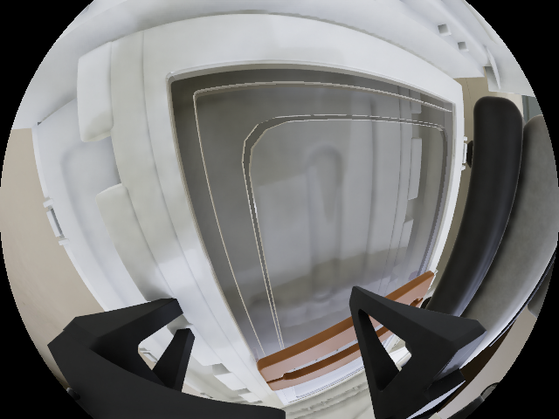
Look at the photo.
So how far away from us is the spot at (98, 161) in this picture, in millimetres?
Answer: 72
Please report the distance between the lens and the spot at (203, 409). [millimetres]
Answer: 20
How far away from the viewer does the spot at (78, 165) sit, in millimetres?
Answer: 67
how far away is the spot at (119, 265) from the camera in this shot
[millimetres]
Answer: 96
How far off is the spot at (219, 10) from whoever took this picture, in millimetres?
Answer: 45
